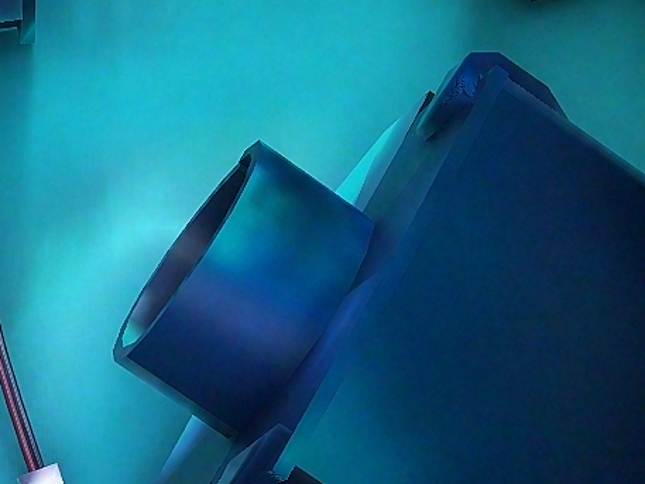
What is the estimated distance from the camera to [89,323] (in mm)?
518

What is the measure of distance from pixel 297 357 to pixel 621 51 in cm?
11.1

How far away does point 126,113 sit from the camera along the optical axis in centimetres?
53.5

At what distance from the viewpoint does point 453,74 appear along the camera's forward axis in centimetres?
45.8

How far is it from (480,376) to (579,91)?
10.7cm

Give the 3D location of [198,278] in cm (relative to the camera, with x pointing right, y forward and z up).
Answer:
(-1.3, 44.1, -0.4)

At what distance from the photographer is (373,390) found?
431 millimetres

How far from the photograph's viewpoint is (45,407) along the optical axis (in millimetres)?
511

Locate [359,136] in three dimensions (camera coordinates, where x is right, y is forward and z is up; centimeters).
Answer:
(0.5, 53.3, 1.3)

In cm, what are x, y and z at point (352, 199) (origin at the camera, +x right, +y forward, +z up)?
(0.3, 47.7, 0.5)

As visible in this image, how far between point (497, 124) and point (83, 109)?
0.332 ft

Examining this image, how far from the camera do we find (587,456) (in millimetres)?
438

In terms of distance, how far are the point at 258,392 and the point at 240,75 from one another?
100 millimetres

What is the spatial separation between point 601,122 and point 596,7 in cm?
1.8

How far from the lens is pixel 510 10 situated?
1.782 feet

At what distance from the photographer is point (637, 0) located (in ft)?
1.785

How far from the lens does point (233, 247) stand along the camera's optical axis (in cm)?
44.2
